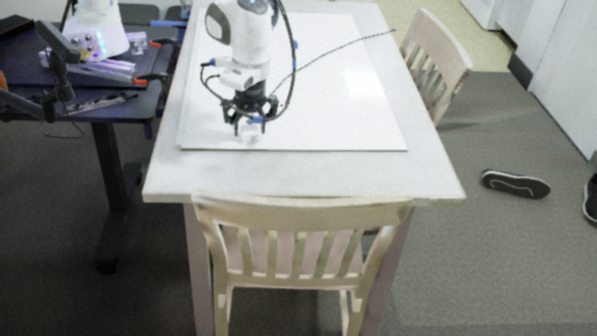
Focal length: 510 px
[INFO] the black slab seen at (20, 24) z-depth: 1.74 m
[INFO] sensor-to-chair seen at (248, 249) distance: 1.12 m
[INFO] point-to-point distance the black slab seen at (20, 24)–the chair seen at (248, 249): 1.24 m
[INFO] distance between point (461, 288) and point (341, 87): 0.95 m
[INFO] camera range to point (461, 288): 1.95 m
